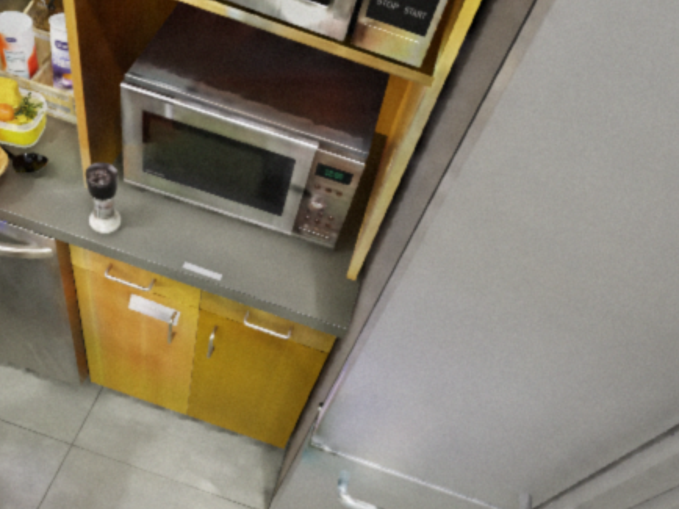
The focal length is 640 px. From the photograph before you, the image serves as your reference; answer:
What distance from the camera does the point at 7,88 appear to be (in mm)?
1304

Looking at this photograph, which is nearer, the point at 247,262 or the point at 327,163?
the point at 327,163

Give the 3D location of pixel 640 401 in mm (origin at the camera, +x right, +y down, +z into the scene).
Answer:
(412, 202, 900)

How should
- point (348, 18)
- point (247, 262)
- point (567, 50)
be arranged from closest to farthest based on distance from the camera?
1. point (567, 50)
2. point (348, 18)
3. point (247, 262)

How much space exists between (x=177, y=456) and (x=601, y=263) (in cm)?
151.0

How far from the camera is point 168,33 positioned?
1244 mm

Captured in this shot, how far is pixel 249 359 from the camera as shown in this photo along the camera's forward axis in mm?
1506

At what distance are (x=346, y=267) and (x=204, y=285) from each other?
0.989ft

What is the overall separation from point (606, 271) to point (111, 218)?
0.917 m

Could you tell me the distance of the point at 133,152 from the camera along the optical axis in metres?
1.258

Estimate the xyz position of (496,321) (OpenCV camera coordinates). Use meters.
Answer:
(0.204, 0.087, 0.841)

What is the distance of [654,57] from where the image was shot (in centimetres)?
52.9

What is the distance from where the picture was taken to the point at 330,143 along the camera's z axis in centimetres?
116.7

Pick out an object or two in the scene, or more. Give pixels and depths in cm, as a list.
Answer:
- carrot (5, 111): 128.2 cm
- cabinet door (265, 368): 152.2 cm

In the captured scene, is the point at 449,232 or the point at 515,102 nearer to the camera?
the point at 515,102

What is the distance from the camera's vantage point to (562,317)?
803 millimetres

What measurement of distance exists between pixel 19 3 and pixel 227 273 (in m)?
0.833

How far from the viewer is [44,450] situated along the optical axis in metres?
1.795
